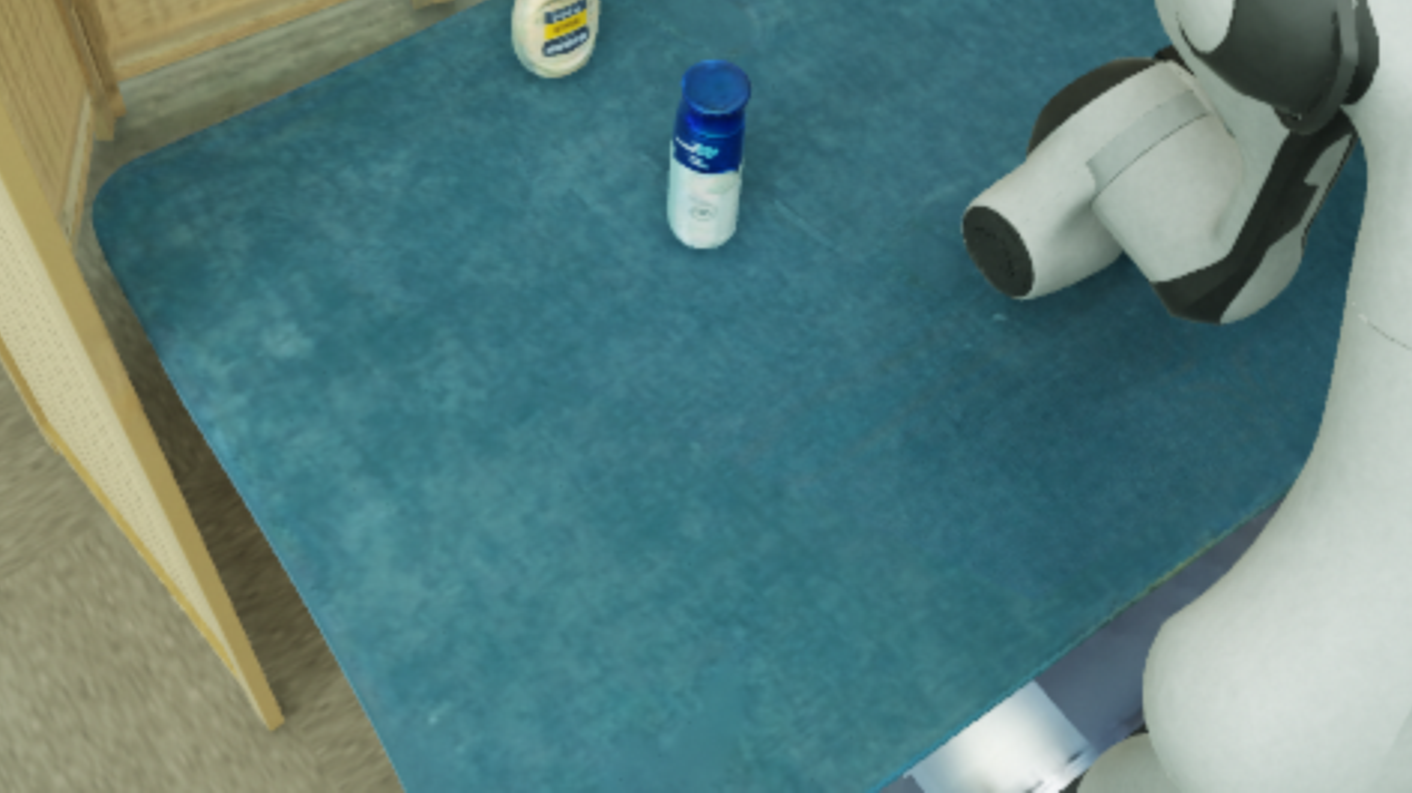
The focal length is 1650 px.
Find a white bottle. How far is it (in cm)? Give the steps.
Position in the image: (563, 34)
Edges: (511, 17), (598, 17)
Apparent span = 598 − 511 = 87 px
True span ≈ 7.2 cm
Distance from the camera = focal length × true span / apparent span = 1650 × 7.2 / 87 = 136.6 cm
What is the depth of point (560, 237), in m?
1.257
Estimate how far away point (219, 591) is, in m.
1.486
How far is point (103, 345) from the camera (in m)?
1.107
